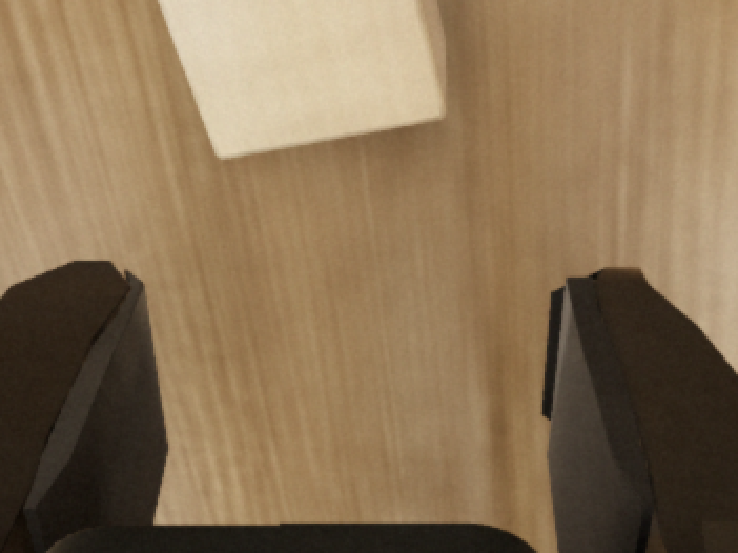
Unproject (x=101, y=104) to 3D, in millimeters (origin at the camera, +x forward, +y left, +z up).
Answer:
(157, 43, 28)

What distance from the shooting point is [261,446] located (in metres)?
0.197

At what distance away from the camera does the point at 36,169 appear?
16.4 cm

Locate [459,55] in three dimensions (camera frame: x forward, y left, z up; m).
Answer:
(0.150, -0.014, 0.034)

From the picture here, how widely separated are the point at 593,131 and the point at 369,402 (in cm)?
6.8

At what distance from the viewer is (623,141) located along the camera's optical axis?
0.156m

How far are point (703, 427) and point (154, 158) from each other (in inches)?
4.26

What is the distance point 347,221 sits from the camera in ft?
0.548

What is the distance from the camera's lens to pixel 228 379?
18.8 cm

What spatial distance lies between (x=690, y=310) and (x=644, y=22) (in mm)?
55

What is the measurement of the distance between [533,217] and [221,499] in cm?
9.1

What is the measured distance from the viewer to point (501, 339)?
179 millimetres

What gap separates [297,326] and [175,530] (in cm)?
14.0

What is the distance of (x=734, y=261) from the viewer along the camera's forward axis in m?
0.168

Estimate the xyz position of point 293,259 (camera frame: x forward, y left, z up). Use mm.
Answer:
(172, 13, 3)

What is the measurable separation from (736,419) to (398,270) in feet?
0.312

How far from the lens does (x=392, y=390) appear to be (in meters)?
0.187

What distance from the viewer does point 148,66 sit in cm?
15.3
